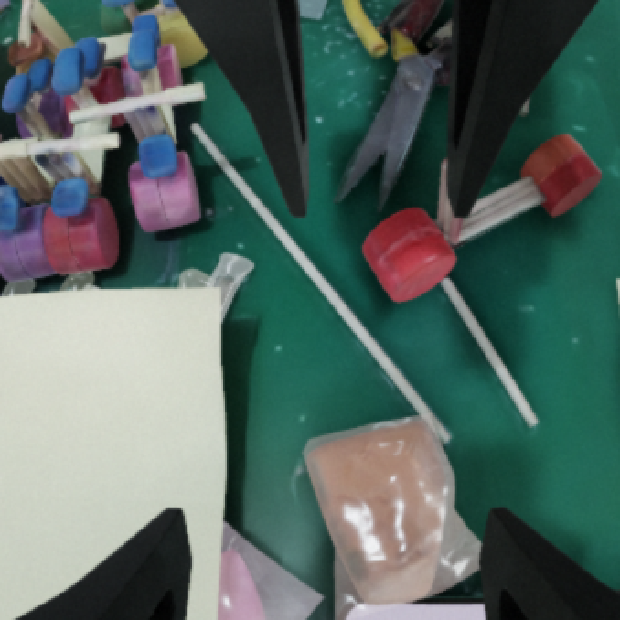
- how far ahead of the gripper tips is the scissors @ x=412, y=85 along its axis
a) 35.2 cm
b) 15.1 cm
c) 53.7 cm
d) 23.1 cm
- d)
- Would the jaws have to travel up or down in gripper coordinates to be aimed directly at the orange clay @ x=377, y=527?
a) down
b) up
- a)
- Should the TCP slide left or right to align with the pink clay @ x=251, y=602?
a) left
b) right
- a)
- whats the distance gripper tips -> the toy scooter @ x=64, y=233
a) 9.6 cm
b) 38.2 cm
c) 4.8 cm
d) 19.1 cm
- d)
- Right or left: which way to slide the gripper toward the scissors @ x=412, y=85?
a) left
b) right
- b)
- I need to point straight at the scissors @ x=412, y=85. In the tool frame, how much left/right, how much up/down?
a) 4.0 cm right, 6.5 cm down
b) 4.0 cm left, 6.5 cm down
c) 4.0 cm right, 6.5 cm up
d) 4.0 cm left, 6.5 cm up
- c)
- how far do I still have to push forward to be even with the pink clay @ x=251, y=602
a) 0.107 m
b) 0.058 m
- b)
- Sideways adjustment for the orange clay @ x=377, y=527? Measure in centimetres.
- 1.6 cm right
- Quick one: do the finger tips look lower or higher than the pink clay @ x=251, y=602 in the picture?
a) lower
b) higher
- b)
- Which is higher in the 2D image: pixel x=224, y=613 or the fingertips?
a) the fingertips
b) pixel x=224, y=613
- a)
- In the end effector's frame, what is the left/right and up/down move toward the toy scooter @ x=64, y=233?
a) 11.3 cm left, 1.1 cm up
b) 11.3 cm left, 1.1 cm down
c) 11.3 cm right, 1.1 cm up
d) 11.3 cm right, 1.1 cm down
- a)
